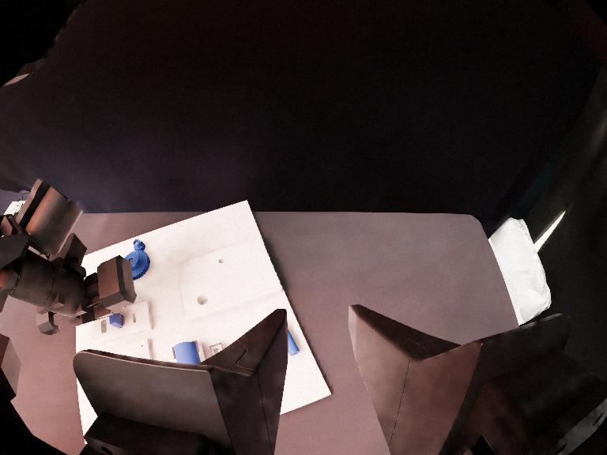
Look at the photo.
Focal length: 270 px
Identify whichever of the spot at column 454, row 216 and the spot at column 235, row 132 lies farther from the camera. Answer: the spot at column 235, row 132
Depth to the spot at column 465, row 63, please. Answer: 55.8 cm
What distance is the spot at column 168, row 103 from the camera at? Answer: 70.6 cm
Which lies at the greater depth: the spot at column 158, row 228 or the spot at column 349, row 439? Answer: the spot at column 158, row 228
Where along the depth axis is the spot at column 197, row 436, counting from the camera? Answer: 3.3 cm
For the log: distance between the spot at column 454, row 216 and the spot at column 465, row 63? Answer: 44.5 cm
